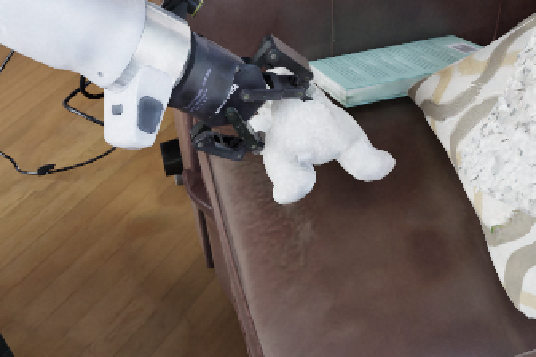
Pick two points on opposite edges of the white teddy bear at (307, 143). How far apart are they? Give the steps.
Physical size ~ 10.8 cm
Endpoints: (263, 158), (360, 127)
Size in pixels = sqrt((360 - 263)**2 + (158 - 127)**2) = 102 px
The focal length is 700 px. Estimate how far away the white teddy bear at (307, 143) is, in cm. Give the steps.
Distance from the camera = focal length * physical size / size in pixels = 700 * 10.8 / 102 = 74.1 cm
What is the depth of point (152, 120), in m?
0.611
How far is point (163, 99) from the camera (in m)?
0.615
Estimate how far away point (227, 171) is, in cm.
87.4
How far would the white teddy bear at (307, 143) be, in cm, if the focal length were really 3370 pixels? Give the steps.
Distance from the camera = focal length * physical size / size in pixels = 3370 * 10.8 / 102 = 356.8 cm
